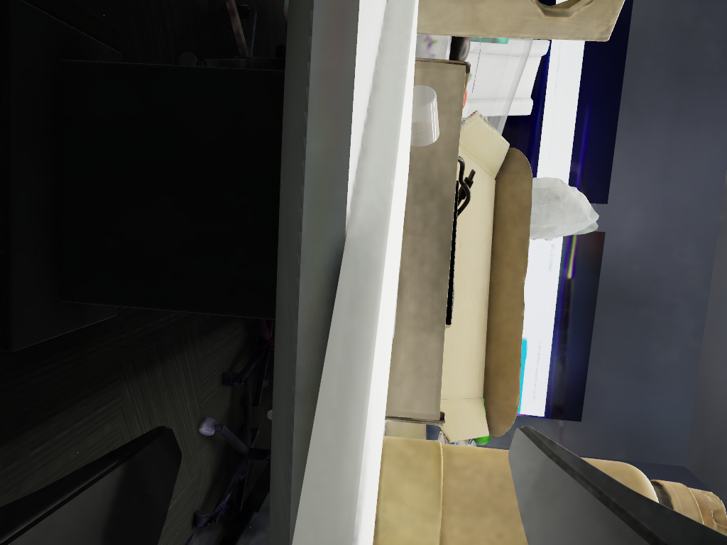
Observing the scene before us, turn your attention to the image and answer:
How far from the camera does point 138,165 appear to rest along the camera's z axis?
3.910 ft

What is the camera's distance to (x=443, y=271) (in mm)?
390

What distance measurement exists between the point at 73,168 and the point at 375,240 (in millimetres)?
1264

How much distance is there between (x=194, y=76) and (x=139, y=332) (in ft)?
2.770

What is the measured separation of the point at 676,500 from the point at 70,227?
1.214 metres

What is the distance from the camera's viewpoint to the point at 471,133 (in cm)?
55.3

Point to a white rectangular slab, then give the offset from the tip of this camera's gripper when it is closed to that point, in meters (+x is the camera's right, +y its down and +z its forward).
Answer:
(348, 367), offset (0.001, -0.018, -0.014)

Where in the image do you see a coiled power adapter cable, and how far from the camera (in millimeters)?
(467, 184), 450 millimeters

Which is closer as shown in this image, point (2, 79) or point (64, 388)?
point (2, 79)

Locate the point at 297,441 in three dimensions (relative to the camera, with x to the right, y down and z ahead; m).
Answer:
(-0.016, 0.041, 0.137)

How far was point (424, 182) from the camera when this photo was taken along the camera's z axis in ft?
1.310

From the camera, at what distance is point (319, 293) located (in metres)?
0.130

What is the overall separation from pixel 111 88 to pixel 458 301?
977mm

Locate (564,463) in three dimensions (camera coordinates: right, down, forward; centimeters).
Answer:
(3.3, 3.2, 9.4)

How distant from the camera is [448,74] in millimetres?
412

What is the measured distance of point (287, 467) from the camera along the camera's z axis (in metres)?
0.144

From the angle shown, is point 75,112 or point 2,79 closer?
point 2,79

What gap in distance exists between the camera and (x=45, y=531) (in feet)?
0.241

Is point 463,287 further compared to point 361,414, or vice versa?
point 463,287
